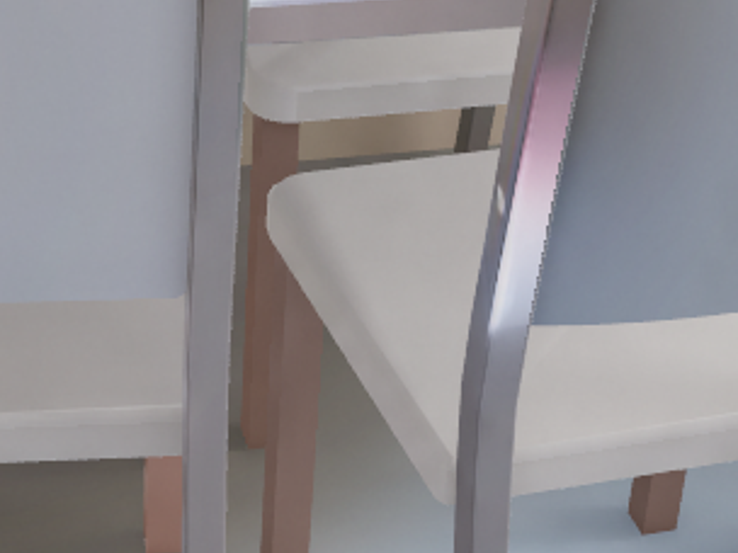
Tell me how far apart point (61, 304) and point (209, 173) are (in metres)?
0.324

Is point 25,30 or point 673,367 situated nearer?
point 25,30

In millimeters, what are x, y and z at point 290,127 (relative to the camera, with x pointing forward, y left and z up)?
(2073, 72, 136)

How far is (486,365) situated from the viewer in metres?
1.522

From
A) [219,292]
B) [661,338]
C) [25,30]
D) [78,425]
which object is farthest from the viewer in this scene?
[661,338]

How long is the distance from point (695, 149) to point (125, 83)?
36.1 centimetres

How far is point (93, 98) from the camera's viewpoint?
1405 millimetres

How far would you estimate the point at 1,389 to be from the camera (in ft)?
5.354

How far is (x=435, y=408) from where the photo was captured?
65.13 inches

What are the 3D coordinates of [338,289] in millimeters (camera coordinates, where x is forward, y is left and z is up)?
(1769, 24, -10)

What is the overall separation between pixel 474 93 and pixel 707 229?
0.612m

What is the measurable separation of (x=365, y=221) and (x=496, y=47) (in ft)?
1.078

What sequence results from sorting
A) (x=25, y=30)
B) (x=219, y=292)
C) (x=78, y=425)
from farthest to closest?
(x=78, y=425)
(x=219, y=292)
(x=25, y=30)

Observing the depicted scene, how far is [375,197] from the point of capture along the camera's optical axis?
6.171 feet

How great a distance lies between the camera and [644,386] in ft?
5.553

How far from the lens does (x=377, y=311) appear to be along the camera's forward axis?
5.736 ft

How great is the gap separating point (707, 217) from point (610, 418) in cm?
22.4

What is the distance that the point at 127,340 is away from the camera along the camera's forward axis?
169.1 centimetres

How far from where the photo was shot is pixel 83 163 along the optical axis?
1438 mm

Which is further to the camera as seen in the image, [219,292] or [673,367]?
[673,367]

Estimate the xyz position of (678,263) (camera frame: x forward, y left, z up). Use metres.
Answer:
(1.512, -0.202, 0.009)

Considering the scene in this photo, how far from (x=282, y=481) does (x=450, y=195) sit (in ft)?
1.044

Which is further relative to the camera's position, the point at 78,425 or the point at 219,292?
the point at 78,425
